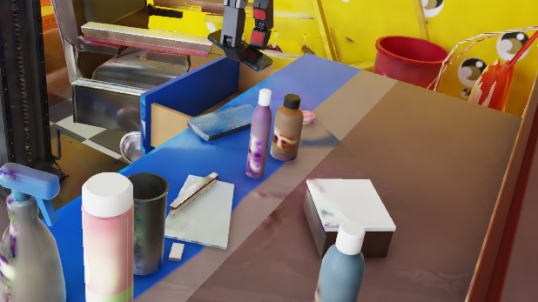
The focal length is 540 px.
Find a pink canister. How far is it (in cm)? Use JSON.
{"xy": [113, 234], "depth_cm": 54.7}
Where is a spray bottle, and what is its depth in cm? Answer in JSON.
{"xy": [35, 258], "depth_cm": 57.6}
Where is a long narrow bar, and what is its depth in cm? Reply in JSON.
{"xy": [185, 195], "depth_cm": 83.6}
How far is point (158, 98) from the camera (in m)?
1.246
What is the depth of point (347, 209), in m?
0.779
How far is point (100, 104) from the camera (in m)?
1.700
